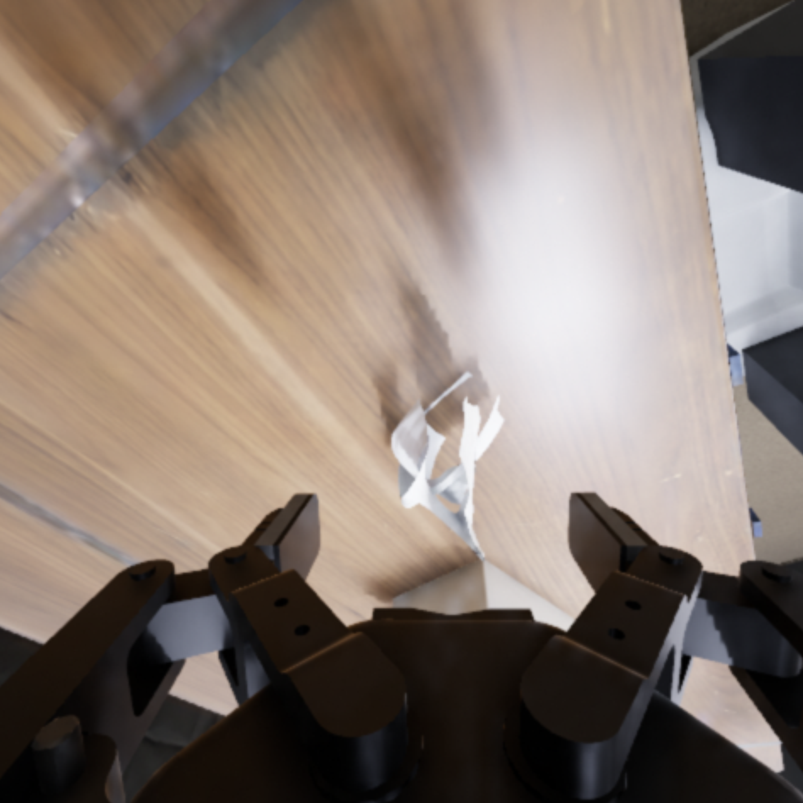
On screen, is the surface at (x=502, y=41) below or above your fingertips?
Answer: above
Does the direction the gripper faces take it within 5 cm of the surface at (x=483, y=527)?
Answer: no
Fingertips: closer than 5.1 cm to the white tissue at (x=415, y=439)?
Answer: no
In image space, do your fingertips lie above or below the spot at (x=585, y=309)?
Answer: below
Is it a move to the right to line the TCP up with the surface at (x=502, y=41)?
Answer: yes
